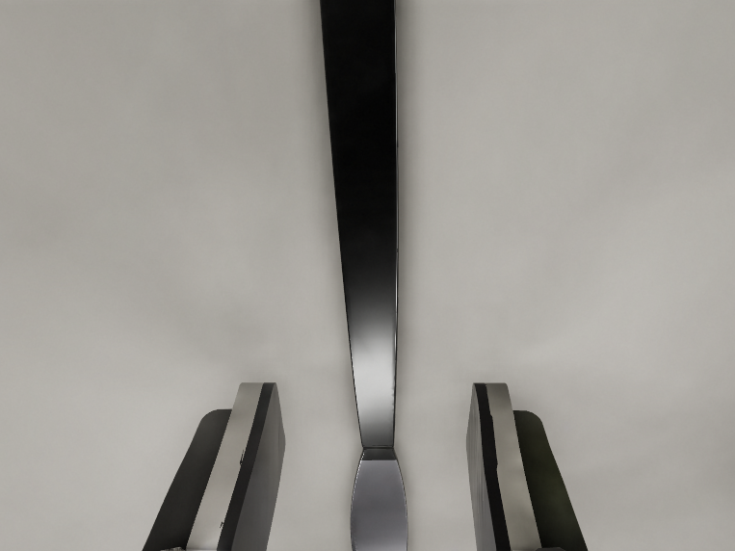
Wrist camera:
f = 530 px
**what is distance of the silver table knife near column 372, row 170 to the camera
Report lengths in cm. Leave out the unit.**
9.3

**Estimate depth: point column 554, row 435. Report lengths in cm. Leave out the unit.**
13.7

**Find the distance between point column 186, row 134 and the camera. Report lengths in cm. Leave out the unit.**
9.4

